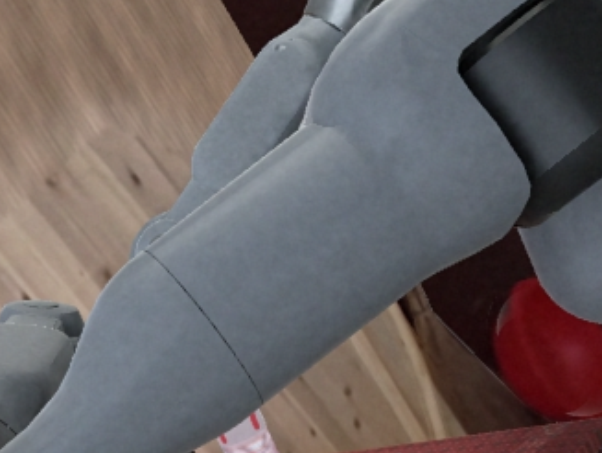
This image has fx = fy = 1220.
**Question:** Please compute the straight-line distance between the point at [457, 21] and the point at [280, 275]. Answer in cm. Use a full sentence.
**Answer:** The actual distance between the point at [457, 21] and the point at [280, 275] is close to 13.2 centimeters.

**Question:** Could you estimate how far the point at [264, 343] is from the camera in cm? Use a full sentence.
**Answer:** In camera coordinates, the point at [264, 343] has a depth of 50.7 centimeters.

**Question:** Camera-to-point at [503, 89] range in cm? Use a full sentence.
**Answer:** From the look of it, the point at [503, 89] is 53.6 centimeters from the camera.

